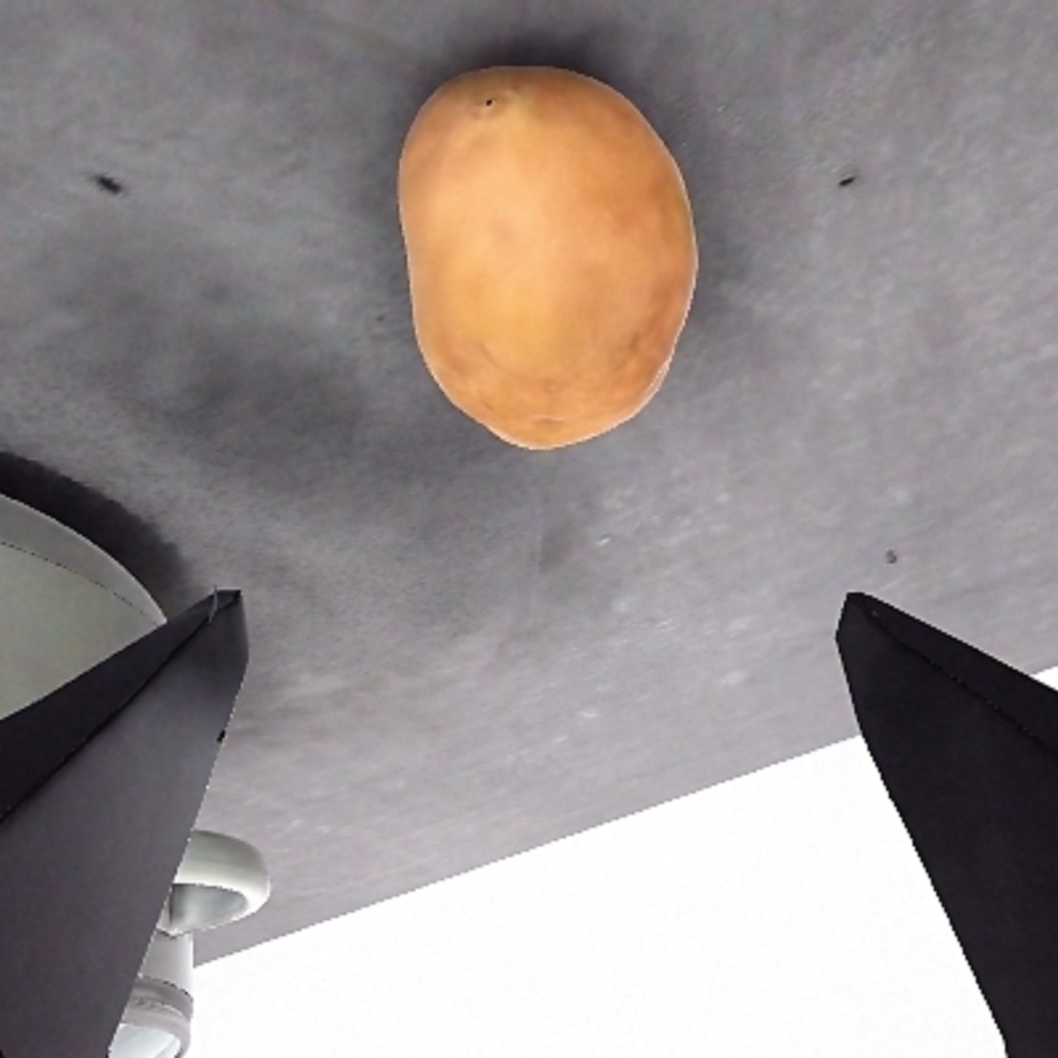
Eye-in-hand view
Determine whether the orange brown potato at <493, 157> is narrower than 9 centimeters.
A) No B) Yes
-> B) Yes
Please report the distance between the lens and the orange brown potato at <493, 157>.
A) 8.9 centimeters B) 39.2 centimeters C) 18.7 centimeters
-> C) 18.7 centimeters
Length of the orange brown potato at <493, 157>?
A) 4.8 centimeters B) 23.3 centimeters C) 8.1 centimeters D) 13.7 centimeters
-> C) 8.1 centimeters
